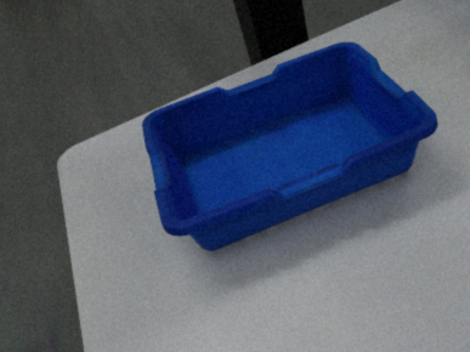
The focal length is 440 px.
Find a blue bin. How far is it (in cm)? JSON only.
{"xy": [317, 140], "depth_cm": 61.6}
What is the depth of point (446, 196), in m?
0.508
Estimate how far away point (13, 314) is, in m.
1.490
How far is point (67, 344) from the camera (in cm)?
137.1
